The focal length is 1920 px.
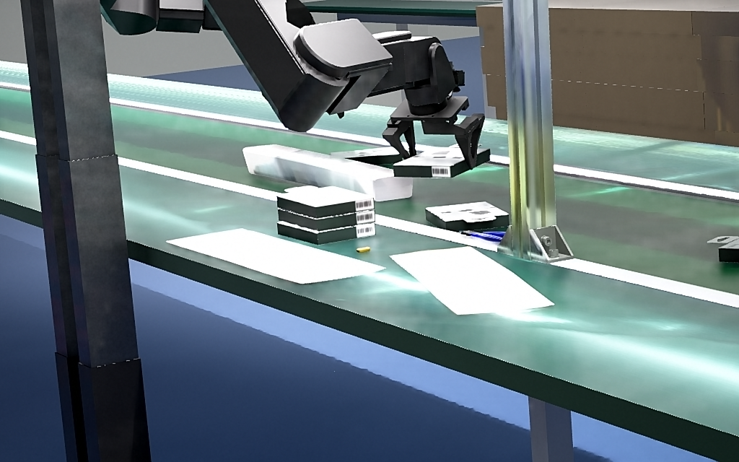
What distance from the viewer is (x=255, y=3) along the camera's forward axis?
8.131 ft

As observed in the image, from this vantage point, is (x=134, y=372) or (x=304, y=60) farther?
(x=134, y=372)

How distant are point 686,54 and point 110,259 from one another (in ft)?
7.234

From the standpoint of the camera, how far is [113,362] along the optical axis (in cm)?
282.3

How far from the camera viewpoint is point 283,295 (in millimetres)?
2445

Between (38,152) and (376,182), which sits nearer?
(38,152)

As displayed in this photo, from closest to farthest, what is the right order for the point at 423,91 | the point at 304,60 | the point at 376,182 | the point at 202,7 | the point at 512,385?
1. the point at 512,385
2. the point at 304,60
3. the point at 423,91
4. the point at 376,182
5. the point at 202,7

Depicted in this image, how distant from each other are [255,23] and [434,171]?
1.379 ft

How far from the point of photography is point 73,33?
8.984ft

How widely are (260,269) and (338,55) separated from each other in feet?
1.045

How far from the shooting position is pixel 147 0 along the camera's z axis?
3.305 m

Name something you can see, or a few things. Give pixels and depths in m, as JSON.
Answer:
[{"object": "white box", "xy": [426, 164], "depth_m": 2.783}, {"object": "white paper sheet", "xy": [259, 250], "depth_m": 2.715}]

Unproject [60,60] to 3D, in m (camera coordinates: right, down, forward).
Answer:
(-0.440, -0.242, 2.733)

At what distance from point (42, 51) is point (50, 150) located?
0.480ft

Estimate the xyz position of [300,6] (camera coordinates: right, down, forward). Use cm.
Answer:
(-12.0, -39.1, 334.6)

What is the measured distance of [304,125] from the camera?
2.473m

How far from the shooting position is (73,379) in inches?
113.90

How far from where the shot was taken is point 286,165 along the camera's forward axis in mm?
3384
